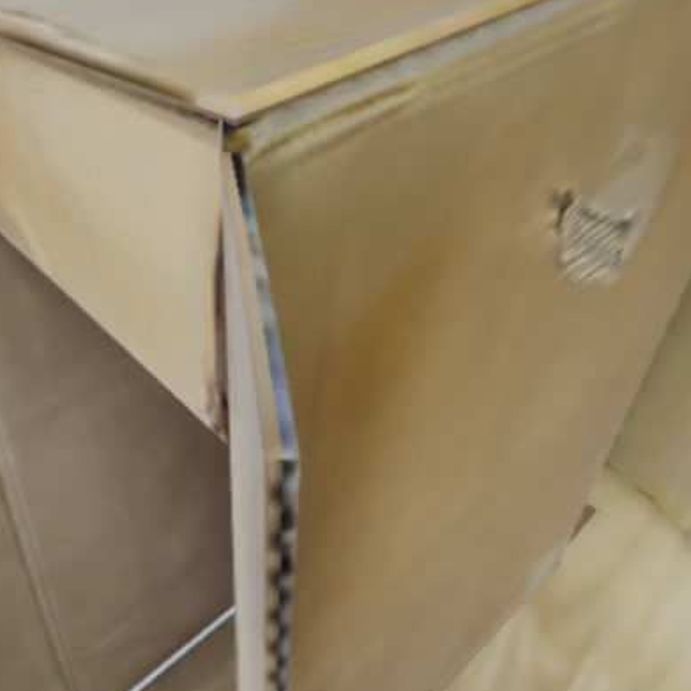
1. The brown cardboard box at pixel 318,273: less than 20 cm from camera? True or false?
true
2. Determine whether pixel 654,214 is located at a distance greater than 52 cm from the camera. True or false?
false
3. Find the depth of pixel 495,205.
Estimated at 19.0 cm.
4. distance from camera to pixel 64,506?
Looks like 29.6 cm.
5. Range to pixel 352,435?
18.6 cm, roughly.
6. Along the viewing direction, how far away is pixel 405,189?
The camera is 15.6 cm from pixel 405,189.
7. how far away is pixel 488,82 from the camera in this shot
Roughly 16.3 cm.
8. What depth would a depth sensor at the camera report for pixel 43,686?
33.6 cm from the camera.
